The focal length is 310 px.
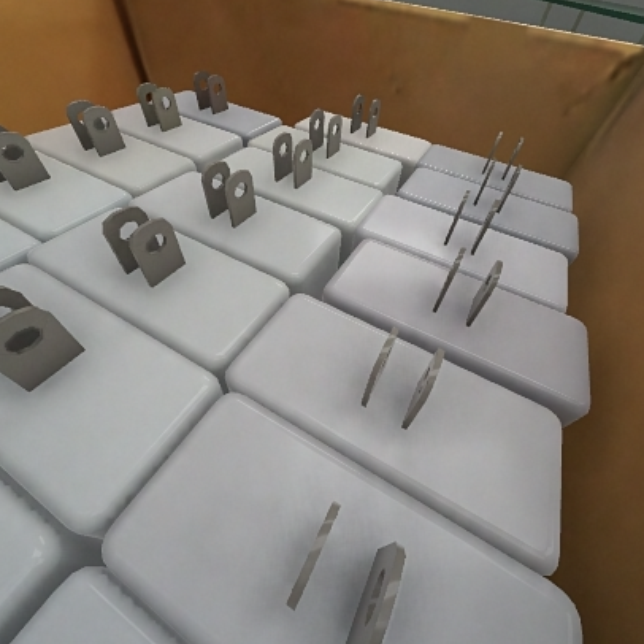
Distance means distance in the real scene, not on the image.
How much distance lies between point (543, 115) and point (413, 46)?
7.2 centimetres

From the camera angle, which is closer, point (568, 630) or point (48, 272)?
point (568, 630)

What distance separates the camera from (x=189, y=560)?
0.130 feet

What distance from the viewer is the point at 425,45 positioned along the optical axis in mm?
134

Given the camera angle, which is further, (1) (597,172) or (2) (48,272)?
(1) (597,172)

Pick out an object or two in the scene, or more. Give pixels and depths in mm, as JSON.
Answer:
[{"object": "finished white charger", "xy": [405, 598], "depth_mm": 38}]

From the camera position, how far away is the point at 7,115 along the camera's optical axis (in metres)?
0.17

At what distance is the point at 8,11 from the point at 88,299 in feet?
0.72

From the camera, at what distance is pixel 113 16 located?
0.619 feet

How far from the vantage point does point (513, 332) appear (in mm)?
59

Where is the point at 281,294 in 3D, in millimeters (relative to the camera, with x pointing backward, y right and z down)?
(-63, -8, -7)

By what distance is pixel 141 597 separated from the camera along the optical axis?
0.126ft

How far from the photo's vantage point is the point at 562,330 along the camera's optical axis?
6.0cm

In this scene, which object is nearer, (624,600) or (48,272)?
(624,600)

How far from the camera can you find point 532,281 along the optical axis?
6.8cm

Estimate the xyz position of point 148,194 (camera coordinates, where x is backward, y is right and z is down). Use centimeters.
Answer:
(-8.1, -4.5, -3.5)

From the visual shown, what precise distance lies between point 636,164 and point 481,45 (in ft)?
0.31

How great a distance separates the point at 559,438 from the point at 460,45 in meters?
0.17
